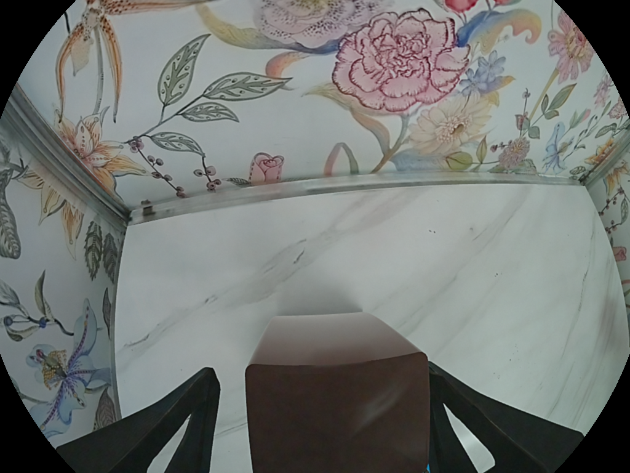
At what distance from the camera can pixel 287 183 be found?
327 mm

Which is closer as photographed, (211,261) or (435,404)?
(435,404)

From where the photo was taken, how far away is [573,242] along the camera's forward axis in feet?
0.843

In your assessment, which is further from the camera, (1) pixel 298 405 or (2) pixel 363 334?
(2) pixel 363 334

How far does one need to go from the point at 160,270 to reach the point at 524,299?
49.6cm

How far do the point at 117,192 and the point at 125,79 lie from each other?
0.204 metres

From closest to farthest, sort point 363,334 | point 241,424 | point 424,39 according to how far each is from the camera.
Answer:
point 363,334 → point 424,39 → point 241,424

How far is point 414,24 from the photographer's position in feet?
0.455

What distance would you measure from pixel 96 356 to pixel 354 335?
40.5cm

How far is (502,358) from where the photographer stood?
0.194m

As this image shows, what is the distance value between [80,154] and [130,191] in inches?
4.23

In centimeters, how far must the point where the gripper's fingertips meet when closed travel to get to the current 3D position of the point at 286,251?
18.3

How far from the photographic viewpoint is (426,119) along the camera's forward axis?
0.250 m

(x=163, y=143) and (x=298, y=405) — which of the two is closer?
(x=298, y=405)

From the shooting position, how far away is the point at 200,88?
18.1 centimetres

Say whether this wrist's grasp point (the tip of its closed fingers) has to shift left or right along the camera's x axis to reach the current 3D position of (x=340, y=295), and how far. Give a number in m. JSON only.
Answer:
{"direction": "right", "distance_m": 0.026}

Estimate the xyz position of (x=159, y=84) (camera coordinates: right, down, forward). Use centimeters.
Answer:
(-15.6, -15.2, 15.9)

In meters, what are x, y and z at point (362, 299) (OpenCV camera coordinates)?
(0.051, 0.066, 0.236)

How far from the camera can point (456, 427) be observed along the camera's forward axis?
16.5 cm

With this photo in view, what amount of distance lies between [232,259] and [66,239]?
0.266 meters

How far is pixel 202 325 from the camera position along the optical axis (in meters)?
0.223

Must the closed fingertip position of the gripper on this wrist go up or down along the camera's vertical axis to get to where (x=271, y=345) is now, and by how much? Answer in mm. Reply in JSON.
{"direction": "up", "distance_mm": 36}

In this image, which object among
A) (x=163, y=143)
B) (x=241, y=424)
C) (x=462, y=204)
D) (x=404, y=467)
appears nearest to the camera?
(x=404, y=467)

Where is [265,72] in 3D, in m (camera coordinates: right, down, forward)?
(-0.048, -0.158, 0.181)

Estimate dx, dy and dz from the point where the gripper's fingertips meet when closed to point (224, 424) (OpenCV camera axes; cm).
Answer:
(-9.7, 13.5, 9.0)

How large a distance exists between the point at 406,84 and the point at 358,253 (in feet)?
0.664

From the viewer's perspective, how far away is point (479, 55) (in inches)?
6.18
